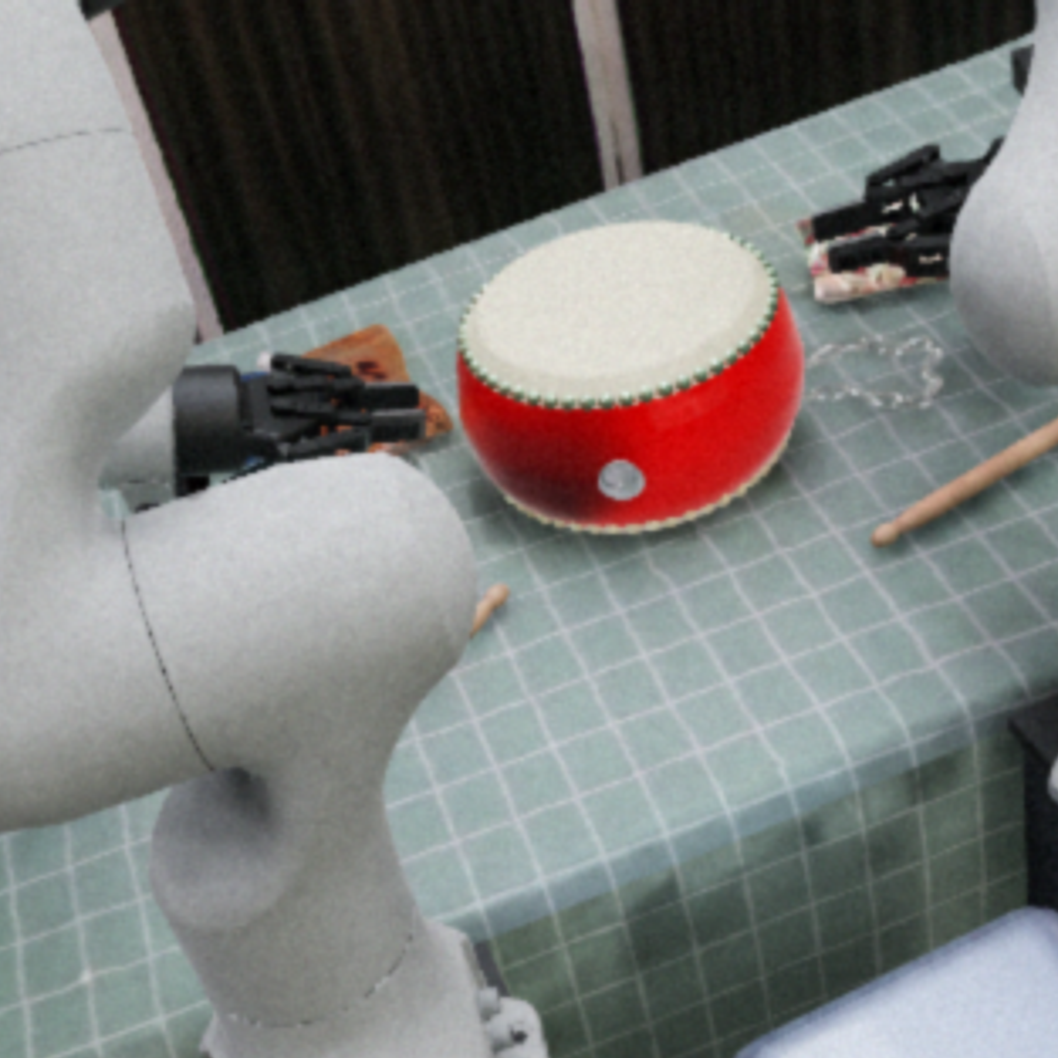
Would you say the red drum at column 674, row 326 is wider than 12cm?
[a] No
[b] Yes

[b]

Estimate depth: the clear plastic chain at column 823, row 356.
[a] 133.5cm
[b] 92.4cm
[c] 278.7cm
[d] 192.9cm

[a]

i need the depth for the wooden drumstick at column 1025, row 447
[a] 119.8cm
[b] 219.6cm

[a]

